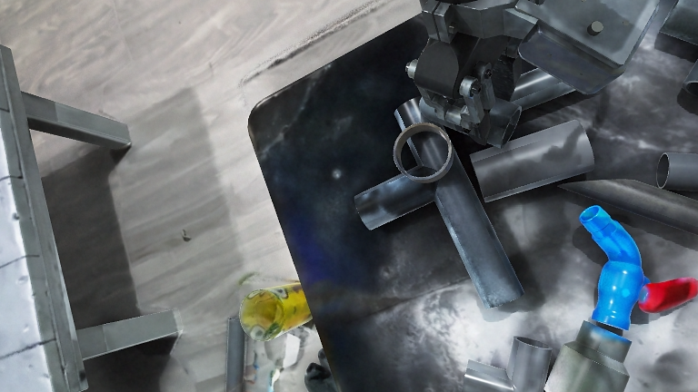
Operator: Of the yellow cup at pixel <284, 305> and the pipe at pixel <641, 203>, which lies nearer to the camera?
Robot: the pipe
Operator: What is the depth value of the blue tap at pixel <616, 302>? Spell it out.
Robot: thirty-two centimetres
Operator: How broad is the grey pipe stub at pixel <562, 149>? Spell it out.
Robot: four centimetres
